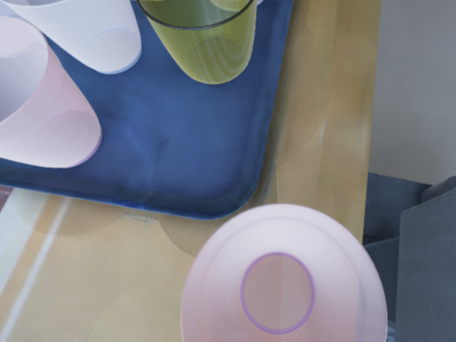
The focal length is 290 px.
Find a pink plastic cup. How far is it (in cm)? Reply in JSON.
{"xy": [258, 323], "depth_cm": 16.4}
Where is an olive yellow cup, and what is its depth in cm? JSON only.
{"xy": [204, 36], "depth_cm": 16.2}
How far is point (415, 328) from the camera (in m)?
0.279
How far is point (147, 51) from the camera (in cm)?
23.8
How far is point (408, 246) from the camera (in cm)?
32.7
